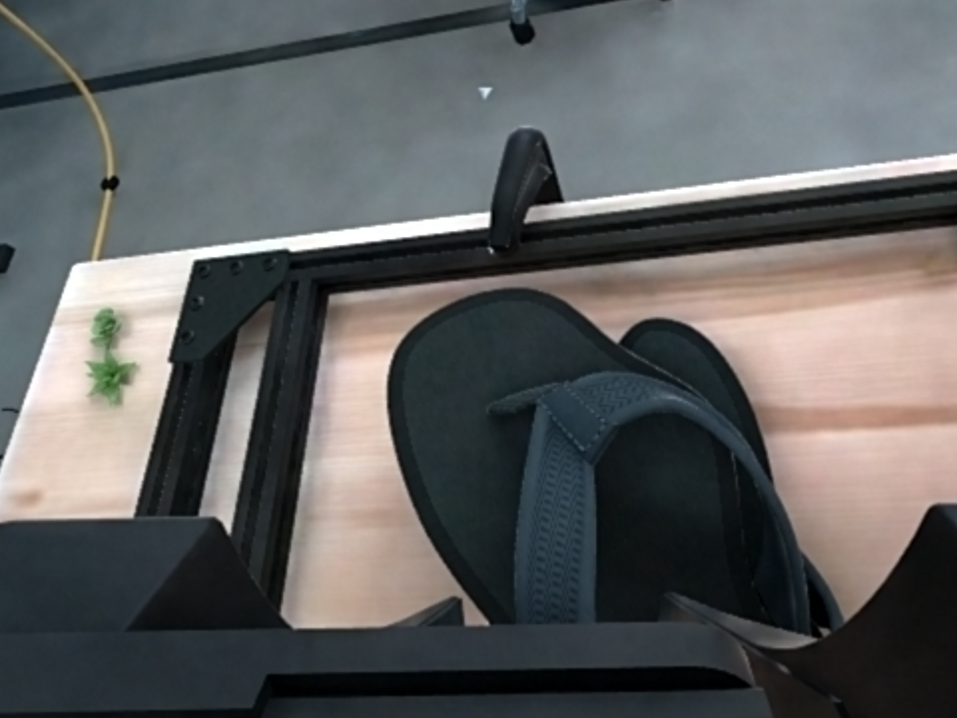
<question>Along the gripper's pointing direction, how far is the fingertip plane from the small green plant sprig, in cm? A rough figure will do.</question>
<answer>20</answer>
<question>How far do the arm's fingertips sit from the surface at (220, 375), in cm? A rough figure will do.</question>
<answer>26</answer>
<question>How far must I translate sideways so my jaws align with the small green plant sprig, in cm? A rough figure will do.</question>
<answer>left by 26</answer>
